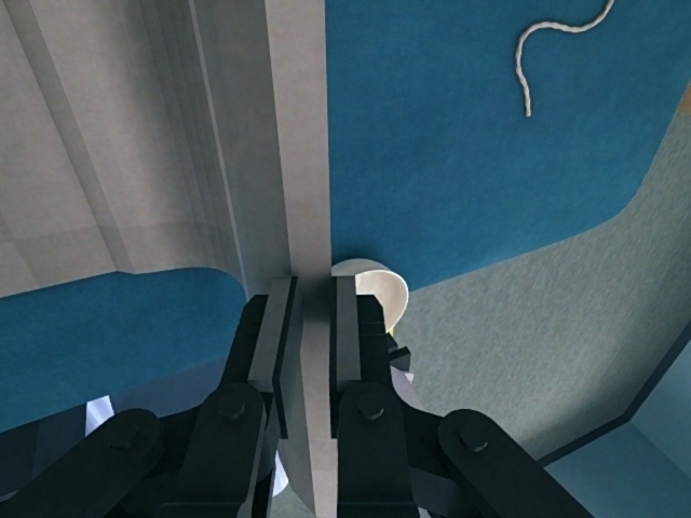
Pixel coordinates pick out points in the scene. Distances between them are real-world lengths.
distance between pixel (200, 213) and pixel (407, 226) = 252 millimetres
distance between pixel (244, 310) and pixel (135, 121) = 252 millimetres
distance between pixel (11, 160) and pixel (221, 194) = 148 millimetres
pixel (135, 121) z-depth = 298 millimetres
deeper object, pixel (244, 310) vs pixel (310, 461) = pixel (310, 461)
pixel (200, 213) camera distance = 343 millimetres
pixel (407, 226) depth (from camera) = 503 millimetres
camera depth of pixel (11, 160) = 297 millimetres
